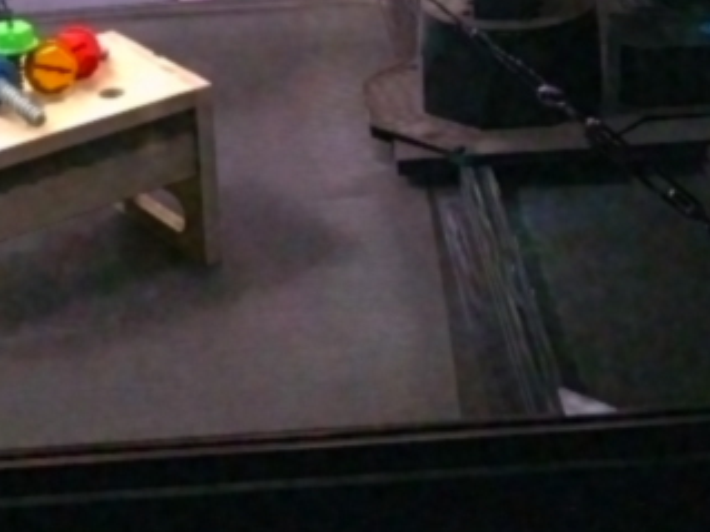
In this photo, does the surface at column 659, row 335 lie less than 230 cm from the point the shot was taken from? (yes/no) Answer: yes
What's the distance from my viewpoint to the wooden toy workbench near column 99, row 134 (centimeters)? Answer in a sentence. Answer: It's 124 cm away.
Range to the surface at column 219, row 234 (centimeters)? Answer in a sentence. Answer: The surface at column 219, row 234 sits about 133 cm away.
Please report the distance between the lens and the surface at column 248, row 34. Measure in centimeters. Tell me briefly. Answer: Roughly 170 cm.
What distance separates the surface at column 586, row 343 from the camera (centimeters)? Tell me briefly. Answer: 123 cm.
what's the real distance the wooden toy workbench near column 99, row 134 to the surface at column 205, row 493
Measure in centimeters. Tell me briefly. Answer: About 26 cm.
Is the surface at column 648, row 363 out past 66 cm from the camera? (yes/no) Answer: yes
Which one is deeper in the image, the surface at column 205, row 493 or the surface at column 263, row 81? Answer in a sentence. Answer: The surface at column 263, row 81 is deeper.
